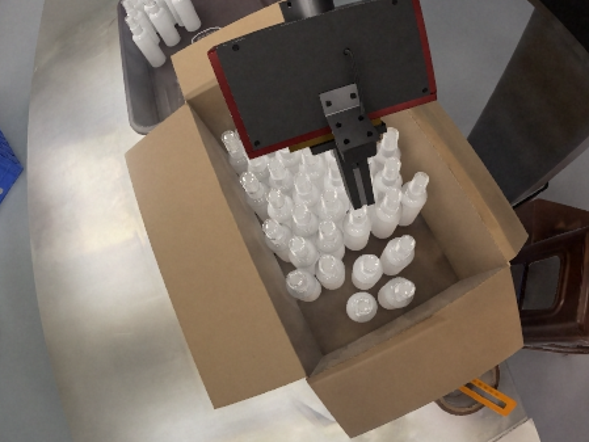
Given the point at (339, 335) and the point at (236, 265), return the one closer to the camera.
point at (236, 265)
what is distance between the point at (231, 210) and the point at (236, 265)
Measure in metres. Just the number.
0.063
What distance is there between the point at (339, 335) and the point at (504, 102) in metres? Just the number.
0.420
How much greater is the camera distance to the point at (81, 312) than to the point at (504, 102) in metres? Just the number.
0.173
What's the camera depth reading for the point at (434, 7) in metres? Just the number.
1.669
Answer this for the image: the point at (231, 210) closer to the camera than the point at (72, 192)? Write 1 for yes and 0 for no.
1
